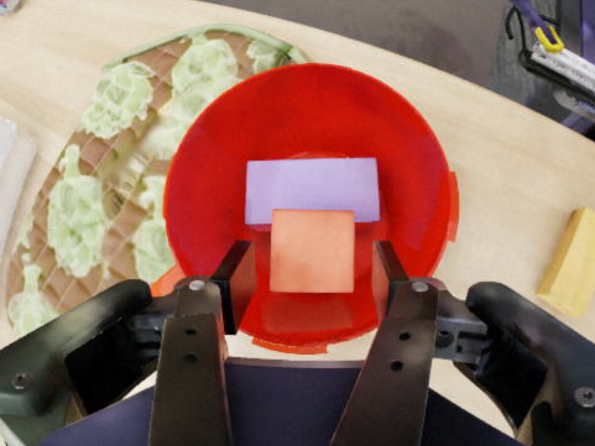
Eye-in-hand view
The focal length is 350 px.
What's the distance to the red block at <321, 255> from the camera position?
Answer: Around 0.151 meters.
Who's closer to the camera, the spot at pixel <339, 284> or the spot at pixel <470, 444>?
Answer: The spot at pixel <470, 444>.
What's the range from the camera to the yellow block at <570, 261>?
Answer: Around 0.189 meters.
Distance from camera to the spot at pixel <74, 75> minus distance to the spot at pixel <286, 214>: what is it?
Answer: Around 0.138 meters.
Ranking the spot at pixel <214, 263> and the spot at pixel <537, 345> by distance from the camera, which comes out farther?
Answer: The spot at pixel <214, 263>.
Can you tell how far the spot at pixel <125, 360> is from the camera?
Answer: Around 0.091 meters.
